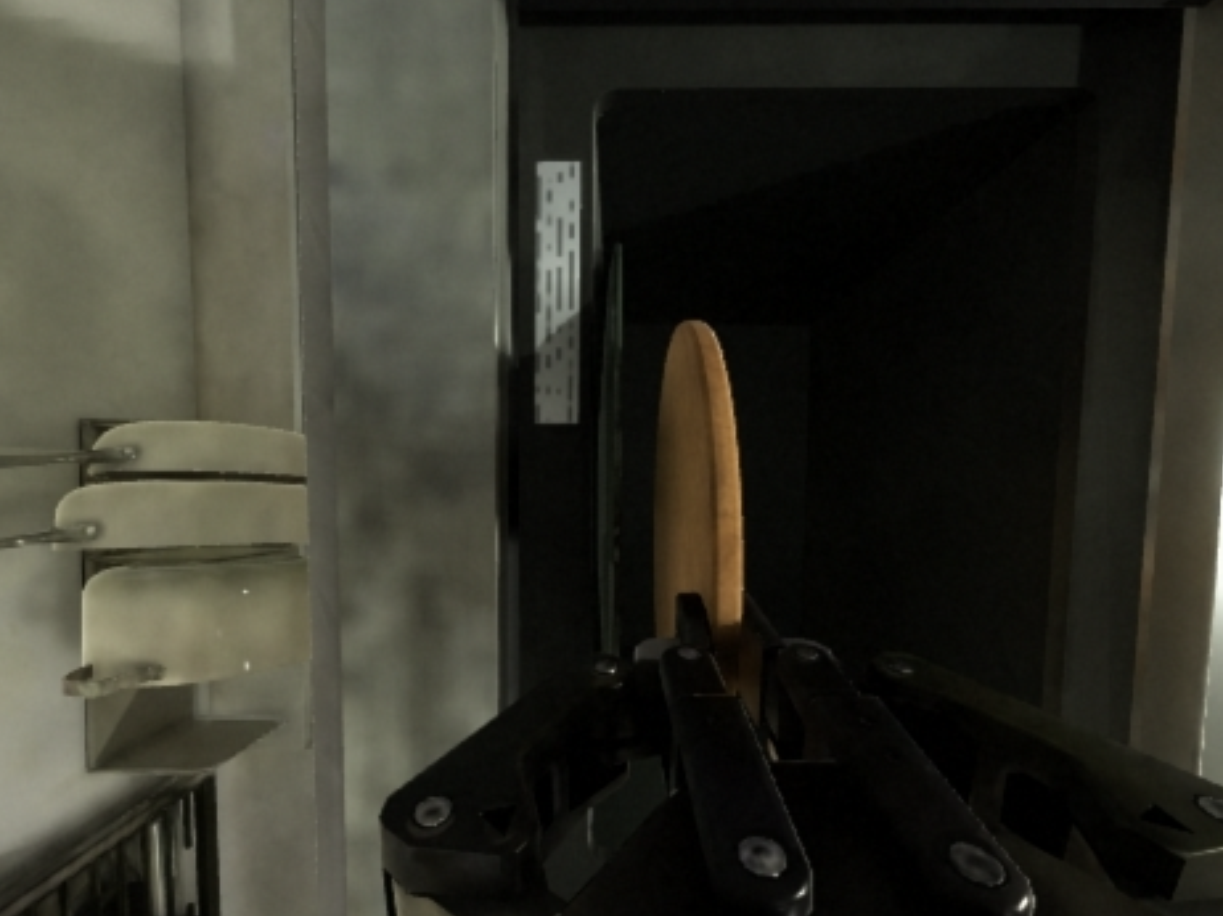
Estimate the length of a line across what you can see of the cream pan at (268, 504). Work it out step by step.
Real span ~ 6.9 cm
Opposite edges: (115, 481), (118, 547)
Apparent span = sqrt((118 - 115)**2 + (547 - 481)**2) = 66 px
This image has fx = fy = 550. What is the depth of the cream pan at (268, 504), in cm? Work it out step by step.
Depth = focal length * real span / apparent span = 550 * 6.9 / 66 = 57.5 cm
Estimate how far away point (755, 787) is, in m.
0.078
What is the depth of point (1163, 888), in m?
0.075
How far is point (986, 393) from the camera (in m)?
0.351
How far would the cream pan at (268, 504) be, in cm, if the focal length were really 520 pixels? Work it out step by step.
Depth = focal length * real span / apparent span = 520 * 6.9 / 66 = 54.4 cm
